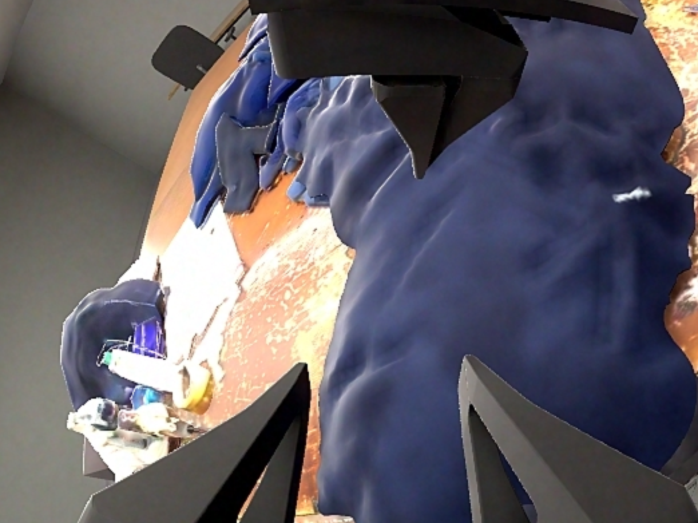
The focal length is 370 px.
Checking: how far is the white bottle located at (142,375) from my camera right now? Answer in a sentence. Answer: The depth at the white bottle located at (142,375) is 0.565 m.
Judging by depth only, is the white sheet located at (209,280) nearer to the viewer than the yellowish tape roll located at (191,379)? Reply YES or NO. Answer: NO
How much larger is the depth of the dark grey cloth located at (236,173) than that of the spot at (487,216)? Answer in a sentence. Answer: Along the depth axis, the dark grey cloth located at (236,173) lies beyond the spot at (487,216) by 0.420 m.
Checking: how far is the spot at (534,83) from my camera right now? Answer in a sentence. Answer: The distance between the camera and the spot at (534,83) comes out to 0.247 m.
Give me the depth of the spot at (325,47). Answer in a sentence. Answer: The distance from the camera to the spot at (325,47) is 0.085 m.
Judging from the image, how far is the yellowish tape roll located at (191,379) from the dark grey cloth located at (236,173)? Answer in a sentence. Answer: The yellowish tape roll located at (191,379) and the dark grey cloth located at (236,173) sit about 0.384 m from each other.
